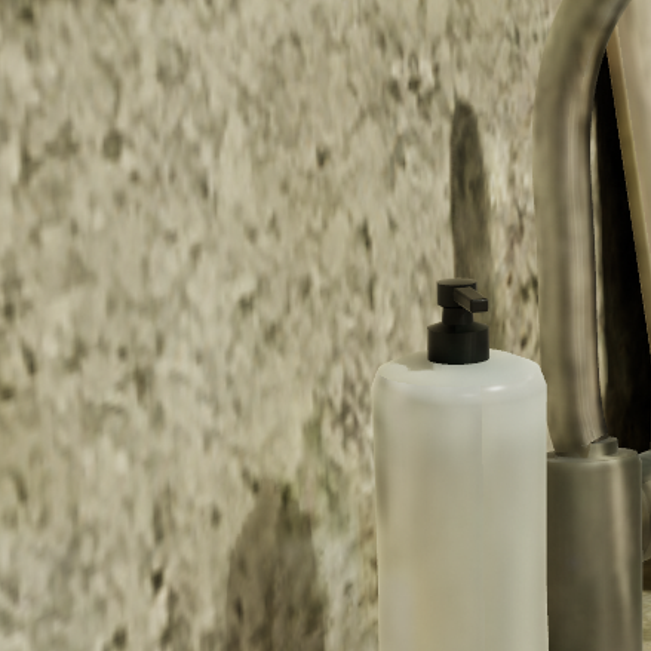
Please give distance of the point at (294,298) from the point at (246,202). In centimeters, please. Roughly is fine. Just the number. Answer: 5
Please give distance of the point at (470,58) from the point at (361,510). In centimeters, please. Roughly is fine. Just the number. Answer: 21
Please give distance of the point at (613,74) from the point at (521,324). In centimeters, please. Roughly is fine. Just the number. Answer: 14
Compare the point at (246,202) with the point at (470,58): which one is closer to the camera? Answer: point at (246,202)
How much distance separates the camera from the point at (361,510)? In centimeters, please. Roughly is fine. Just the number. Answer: 95
